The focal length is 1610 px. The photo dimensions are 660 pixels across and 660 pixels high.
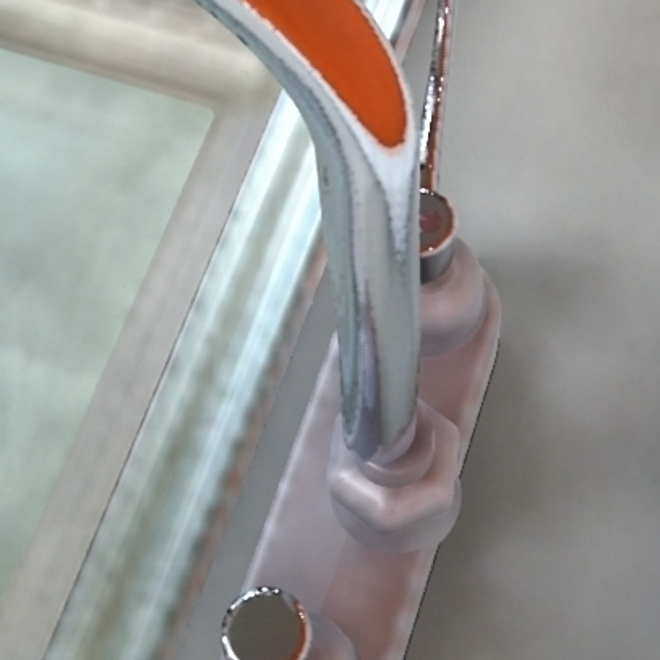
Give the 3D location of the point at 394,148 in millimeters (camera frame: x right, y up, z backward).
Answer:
(10, 27, -235)

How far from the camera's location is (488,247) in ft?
1.47

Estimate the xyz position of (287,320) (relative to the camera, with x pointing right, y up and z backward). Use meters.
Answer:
(-0.011, 0.003, -0.440)

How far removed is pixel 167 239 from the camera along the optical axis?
57.6 cm

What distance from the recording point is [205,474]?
16.65 inches

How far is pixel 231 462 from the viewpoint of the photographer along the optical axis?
0.42 m

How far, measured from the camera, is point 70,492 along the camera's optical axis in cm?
54.1

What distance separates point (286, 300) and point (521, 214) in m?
0.07

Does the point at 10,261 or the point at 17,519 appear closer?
the point at 17,519

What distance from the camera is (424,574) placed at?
0.40 meters

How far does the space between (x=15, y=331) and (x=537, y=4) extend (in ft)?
0.71

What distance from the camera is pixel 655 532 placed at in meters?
0.41

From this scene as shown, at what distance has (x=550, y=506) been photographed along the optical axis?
41.9 centimetres

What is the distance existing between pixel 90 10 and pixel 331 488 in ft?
0.97

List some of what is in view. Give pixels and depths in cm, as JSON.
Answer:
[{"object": "faucet handle", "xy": [257, 647], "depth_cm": 33.9}, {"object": "faucet spout", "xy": [312, 4], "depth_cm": 21.3}]

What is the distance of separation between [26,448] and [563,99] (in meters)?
0.22
